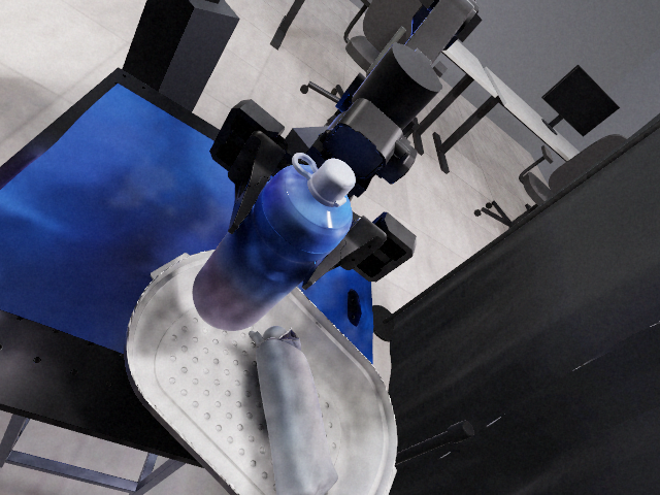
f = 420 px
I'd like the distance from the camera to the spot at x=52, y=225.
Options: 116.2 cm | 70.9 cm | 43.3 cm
43.3 cm
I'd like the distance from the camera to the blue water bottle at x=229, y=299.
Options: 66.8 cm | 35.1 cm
35.1 cm
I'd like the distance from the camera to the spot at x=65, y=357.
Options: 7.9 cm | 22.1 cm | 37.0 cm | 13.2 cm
37.0 cm
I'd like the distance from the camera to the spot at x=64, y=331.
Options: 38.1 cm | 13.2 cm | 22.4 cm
38.1 cm
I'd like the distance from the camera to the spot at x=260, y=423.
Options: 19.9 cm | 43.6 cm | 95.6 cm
43.6 cm
